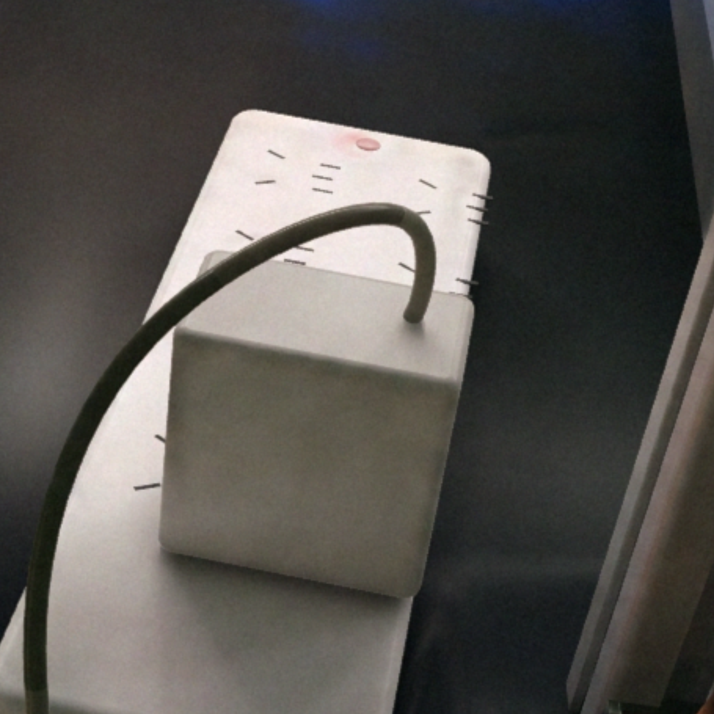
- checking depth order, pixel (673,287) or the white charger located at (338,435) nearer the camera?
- The white charger located at (338,435)
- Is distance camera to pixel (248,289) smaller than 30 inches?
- Yes
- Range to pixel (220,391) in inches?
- 12.4 inches
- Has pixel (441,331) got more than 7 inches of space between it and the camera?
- Yes
